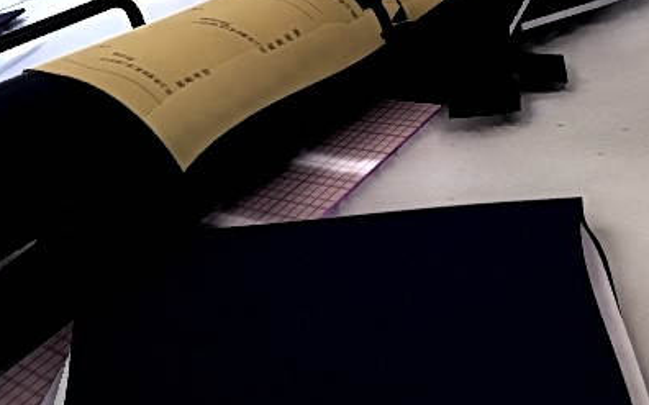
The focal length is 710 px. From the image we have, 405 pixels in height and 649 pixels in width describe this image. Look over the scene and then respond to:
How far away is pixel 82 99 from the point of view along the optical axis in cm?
26.5

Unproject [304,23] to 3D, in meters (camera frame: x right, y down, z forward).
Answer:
(-0.008, -0.076, 0.308)

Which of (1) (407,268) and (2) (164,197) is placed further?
(2) (164,197)

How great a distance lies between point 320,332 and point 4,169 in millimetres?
115

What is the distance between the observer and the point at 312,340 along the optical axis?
0.206 meters

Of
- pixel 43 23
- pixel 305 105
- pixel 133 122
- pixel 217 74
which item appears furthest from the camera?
pixel 43 23

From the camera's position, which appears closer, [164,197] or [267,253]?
[267,253]

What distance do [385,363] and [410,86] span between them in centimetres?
21.1

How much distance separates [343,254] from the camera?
229 mm

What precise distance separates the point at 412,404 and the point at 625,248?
0.094m

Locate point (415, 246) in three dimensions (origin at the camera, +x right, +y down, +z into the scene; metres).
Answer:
(0.029, 0.014, 0.225)

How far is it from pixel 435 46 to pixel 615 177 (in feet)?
0.353

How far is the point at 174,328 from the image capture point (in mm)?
221

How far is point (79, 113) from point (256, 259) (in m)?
0.082

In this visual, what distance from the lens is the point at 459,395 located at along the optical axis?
178 millimetres

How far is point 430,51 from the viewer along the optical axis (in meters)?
0.321

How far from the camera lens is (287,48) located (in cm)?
29.7

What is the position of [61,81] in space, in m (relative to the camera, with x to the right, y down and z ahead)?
(-0.099, -0.046, 0.284)

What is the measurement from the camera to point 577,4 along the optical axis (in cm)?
38.2

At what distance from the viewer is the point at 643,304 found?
20.0 centimetres

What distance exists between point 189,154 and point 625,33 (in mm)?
245

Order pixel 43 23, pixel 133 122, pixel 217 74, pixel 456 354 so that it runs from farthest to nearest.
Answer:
1. pixel 43 23
2. pixel 217 74
3. pixel 133 122
4. pixel 456 354

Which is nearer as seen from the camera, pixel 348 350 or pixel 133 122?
pixel 348 350
